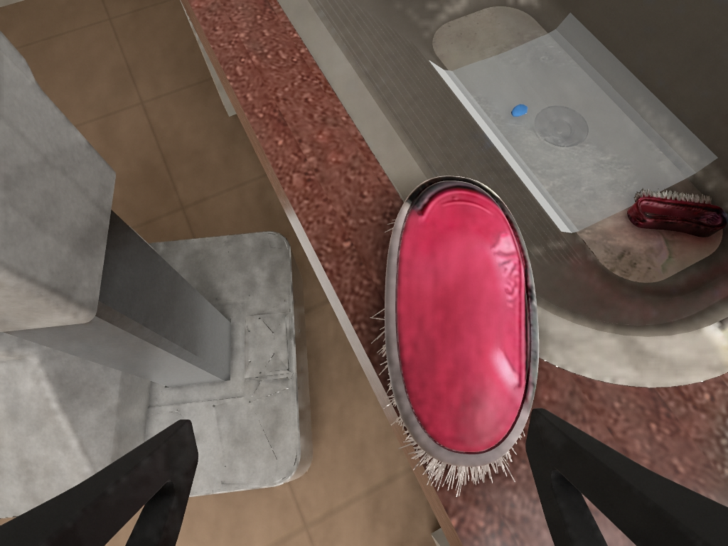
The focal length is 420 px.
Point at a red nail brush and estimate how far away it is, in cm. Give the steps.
Location: (679, 217)
Endpoints: (675, 231), (680, 193)
Apparent size = √((680 − 675)² + (231 − 193)²) = 38 px
Actual size ≈ 4.5 cm
Depth = focal length × actual size ÷ apparent size = 420 × 4.5 ÷ 38 = 49.7 cm
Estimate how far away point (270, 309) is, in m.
0.852
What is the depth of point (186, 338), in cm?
61.3
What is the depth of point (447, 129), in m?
0.401
